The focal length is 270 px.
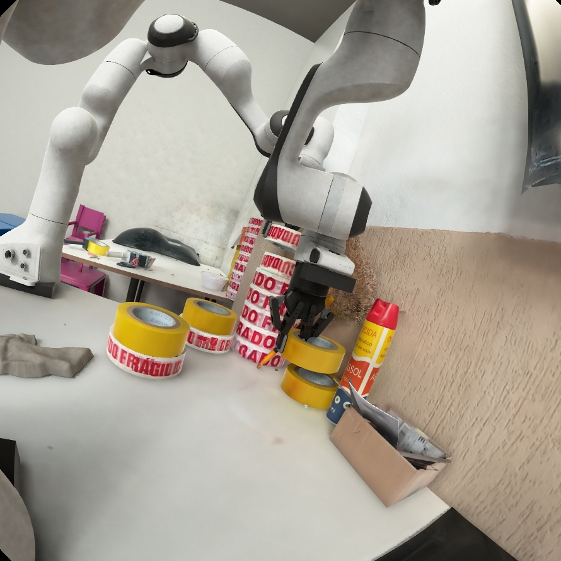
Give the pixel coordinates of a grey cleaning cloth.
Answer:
(36, 362)

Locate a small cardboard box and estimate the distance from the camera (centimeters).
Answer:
[380,461], 27.8 centimeters

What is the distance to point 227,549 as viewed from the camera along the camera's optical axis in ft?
0.46

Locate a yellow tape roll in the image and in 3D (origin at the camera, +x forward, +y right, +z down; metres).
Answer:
(314, 357), at (0.463, 0.061, 0.136)

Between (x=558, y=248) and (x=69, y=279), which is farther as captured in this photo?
(x=69, y=279)

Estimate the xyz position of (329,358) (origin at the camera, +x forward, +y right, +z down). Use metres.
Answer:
(0.467, 0.089, 0.142)

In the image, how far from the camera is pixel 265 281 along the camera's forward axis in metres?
0.61

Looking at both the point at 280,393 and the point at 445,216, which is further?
the point at 280,393

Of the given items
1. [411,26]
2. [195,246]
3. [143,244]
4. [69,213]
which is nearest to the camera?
[411,26]

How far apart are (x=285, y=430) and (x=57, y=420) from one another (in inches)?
12.39

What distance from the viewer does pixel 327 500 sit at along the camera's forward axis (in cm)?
23.4

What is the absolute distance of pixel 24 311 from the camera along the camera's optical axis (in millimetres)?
336

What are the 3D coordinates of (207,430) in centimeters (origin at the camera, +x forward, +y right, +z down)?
(30.4, -9.6, 19.5)

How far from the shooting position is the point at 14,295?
1.174 feet

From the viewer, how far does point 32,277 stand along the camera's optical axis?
411mm

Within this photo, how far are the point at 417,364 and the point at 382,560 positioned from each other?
1.028ft

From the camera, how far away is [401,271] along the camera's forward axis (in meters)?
0.50

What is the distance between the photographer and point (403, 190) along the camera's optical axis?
54.9 centimetres

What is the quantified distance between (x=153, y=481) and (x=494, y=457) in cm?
40.2

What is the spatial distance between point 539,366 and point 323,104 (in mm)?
441
